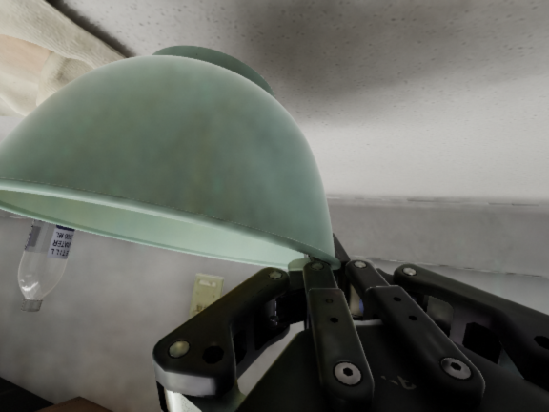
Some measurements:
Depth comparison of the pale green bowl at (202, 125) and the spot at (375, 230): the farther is the spot at (375, 230).
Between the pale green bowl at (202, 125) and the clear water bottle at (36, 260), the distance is 0.650 meters.
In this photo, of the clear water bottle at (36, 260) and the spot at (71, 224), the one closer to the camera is the spot at (71, 224).
